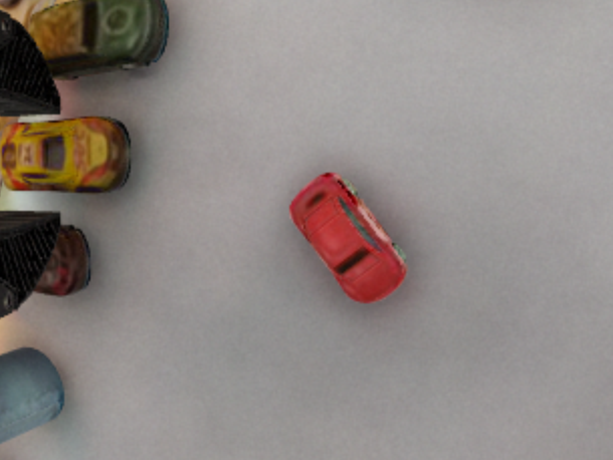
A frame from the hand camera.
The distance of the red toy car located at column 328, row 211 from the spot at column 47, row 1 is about 159 millimeters.
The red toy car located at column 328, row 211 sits 151 millimeters from the camera.
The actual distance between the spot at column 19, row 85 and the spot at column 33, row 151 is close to 48 millimeters.
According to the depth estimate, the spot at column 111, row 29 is 169 millimeters from the camera.
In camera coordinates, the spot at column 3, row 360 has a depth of 206 millimeters.
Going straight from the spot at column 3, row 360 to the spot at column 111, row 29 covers 156 millimeters.
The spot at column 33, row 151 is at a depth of 182 millimeters.
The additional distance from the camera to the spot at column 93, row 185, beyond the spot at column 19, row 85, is 44 millimeters.
